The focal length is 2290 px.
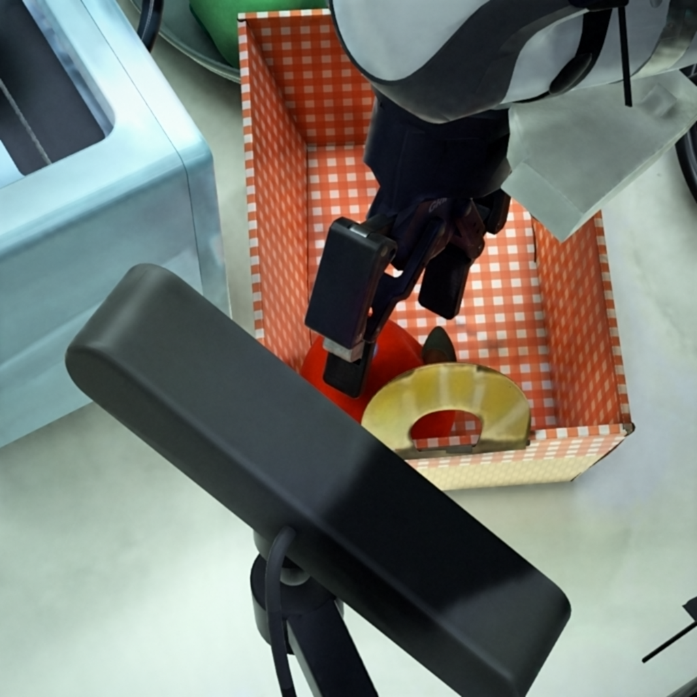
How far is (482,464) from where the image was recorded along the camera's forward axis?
3.768 ft

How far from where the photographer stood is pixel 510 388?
109.3 centimetres

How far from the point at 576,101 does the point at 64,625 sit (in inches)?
14.80

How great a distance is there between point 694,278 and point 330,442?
60.9 centimetres

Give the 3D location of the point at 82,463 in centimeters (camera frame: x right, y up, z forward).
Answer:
(-14.0, -6.1, 121.0)

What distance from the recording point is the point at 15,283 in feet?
3.489

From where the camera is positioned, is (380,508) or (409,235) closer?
(380,508)

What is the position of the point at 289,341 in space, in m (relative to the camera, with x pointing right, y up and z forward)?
(-0.030, 0.004, 1.184)

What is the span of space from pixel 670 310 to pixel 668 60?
336 millimetres

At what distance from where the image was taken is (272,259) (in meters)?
1.181

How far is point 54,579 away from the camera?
1179 millimetres

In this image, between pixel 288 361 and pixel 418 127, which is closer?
pixel 418 127

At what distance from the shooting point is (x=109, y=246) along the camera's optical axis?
108.1cm

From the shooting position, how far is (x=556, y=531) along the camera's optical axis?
118.9cm

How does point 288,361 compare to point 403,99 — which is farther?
point 288,361

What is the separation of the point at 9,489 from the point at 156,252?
17.6 centimetres

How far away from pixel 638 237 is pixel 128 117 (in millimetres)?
335

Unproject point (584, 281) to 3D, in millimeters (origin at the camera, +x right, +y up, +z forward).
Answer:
(121, 34, 1173)

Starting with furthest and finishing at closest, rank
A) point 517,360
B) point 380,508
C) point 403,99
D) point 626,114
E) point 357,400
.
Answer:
point 517,360 → point 357,400 → point 626,114 → point 403,99 → point 380,508

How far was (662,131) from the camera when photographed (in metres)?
1.048

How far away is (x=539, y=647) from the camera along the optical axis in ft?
2.276

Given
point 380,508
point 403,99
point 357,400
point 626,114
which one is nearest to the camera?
point 380,508

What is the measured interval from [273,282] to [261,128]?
0.091 metres
